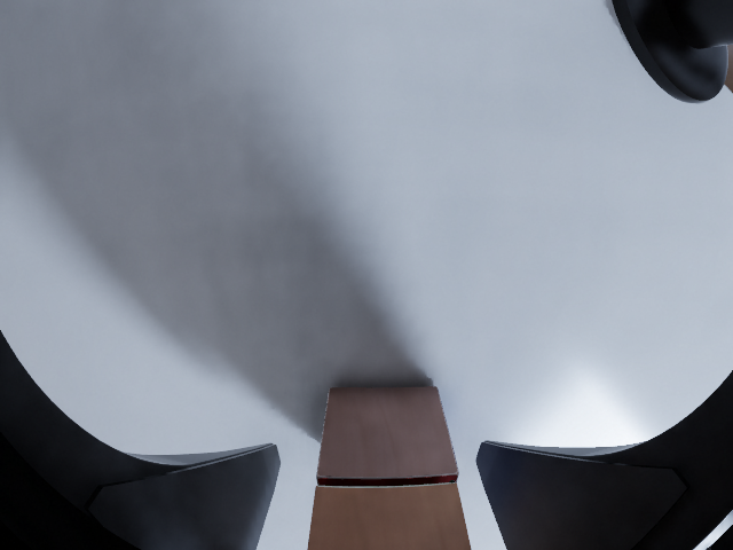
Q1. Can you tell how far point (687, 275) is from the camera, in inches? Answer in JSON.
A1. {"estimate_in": 4.2}

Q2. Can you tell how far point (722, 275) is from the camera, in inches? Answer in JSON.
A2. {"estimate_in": 4.1}

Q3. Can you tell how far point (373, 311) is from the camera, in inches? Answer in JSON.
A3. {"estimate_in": 4.4}

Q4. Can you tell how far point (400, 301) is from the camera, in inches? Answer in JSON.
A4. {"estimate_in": 4.3}

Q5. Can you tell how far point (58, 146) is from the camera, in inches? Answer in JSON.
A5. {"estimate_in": 3.5}

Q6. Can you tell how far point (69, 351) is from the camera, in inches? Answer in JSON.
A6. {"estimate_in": 4.8}

